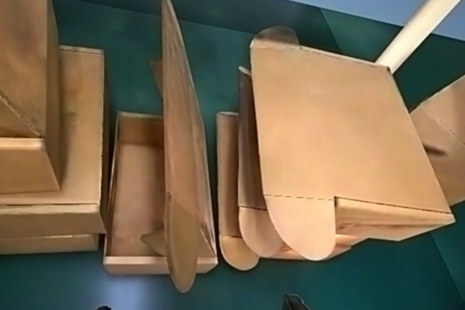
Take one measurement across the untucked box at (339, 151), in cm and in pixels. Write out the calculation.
Physical size: about 20.2 cm
Edge pixels: (305, 47), (368, 237)
Size in pixels = sqrt((368 - 305)^2 + (237 - 47)^2) = 200 px
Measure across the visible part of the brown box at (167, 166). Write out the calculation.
Physical size: about 23.4 cm
Edge pixels: (159, 274), (179, 28)
Size in pixels = sqrt((179 - 159)^2 + (274 - 28)^2) = 247 px
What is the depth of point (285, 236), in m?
0.192
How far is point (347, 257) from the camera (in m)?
0.387
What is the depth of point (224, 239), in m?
0.301
